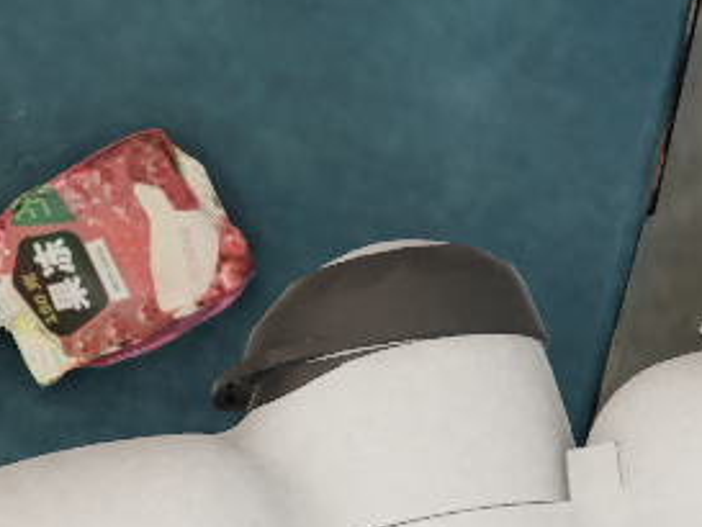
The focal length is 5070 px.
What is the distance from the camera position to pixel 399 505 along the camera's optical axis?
1760 mm

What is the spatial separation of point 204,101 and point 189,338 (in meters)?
0.114

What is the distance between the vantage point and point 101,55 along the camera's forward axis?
238.8 centimetres

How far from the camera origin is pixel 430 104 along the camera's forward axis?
239.2cm

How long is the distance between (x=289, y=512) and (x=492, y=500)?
7.1 cm

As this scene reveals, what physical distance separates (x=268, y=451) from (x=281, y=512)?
28mm

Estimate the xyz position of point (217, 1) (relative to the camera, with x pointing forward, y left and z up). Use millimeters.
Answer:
(2397, 63, 124)

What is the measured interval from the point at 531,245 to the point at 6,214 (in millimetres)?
246

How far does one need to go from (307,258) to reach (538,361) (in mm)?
575

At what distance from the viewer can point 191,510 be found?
1.727 metres

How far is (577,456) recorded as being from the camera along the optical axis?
178.4 centimetres

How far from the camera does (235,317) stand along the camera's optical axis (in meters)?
2.362

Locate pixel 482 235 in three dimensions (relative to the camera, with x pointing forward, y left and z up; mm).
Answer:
(2379, -62, 13)

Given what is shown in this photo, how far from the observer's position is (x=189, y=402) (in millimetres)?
2351

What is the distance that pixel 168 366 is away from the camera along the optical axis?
2354 millimetres

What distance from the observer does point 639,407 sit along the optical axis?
1784 millimetres

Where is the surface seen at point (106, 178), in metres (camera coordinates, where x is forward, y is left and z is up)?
(2.336, 0.112, 0.039)
